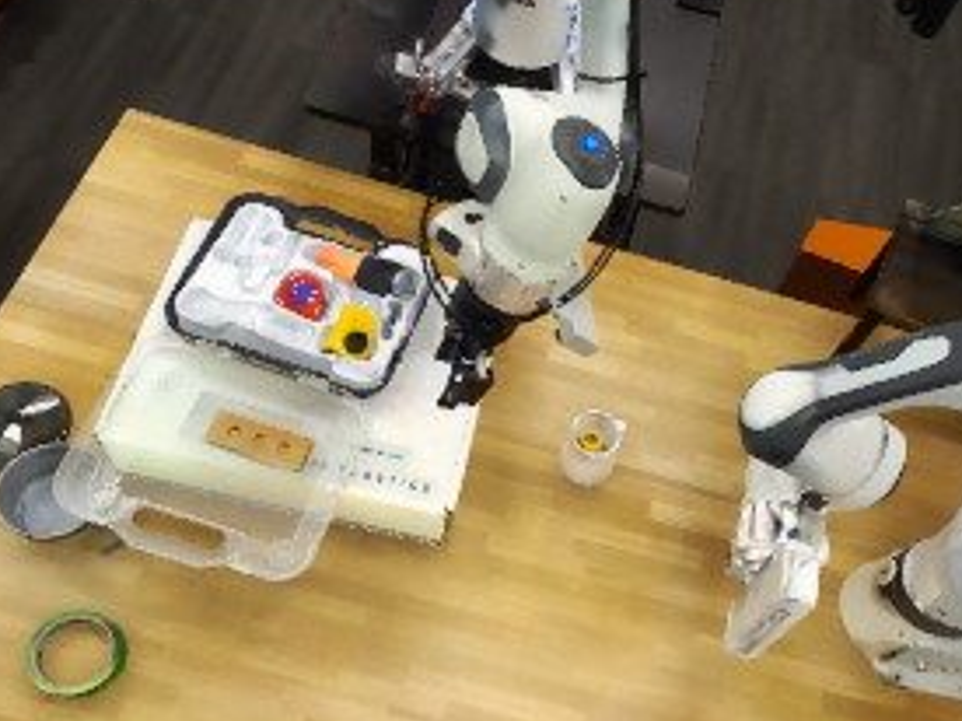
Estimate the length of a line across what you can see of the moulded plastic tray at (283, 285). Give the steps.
Real size ≈ 27.2 cm
Edges: (204, 259), (412, 328)
Size in pixels = √((412 − 204)² + (328 − 259)²) = 219 px
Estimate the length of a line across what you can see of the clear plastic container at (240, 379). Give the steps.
Real size ≈ 28.3 cm
Edges: (147, 338), (367, 436)
Size in pixels = √((367 − 147)² + (436 − 338)²) = 241 px
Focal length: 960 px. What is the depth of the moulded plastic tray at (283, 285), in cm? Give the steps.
Distance from the camera = focal length × real size ÷ size in pixels = 960 × 27.2 ÷ 219 = 119.2 cm
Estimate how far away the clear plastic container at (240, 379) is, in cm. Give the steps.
Distance from the camera = focal length × real size ÷ size in pixels = 960 × 28.3 ÷ 241 = 112.7 cm
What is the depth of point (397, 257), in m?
1.21
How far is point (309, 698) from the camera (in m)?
1.11
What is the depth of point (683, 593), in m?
1.23
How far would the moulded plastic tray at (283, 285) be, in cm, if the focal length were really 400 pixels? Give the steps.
Distance from the camera = focal length × real size ÷ size in pixels = 400 × 27.2 ÷ 219 = 49.7 cm
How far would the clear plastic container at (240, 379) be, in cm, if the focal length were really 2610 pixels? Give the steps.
Distance from the camera = focal length × real size ÷ size in pixels = 2610 × 28.3 ÷ 241 = 306.5 cm
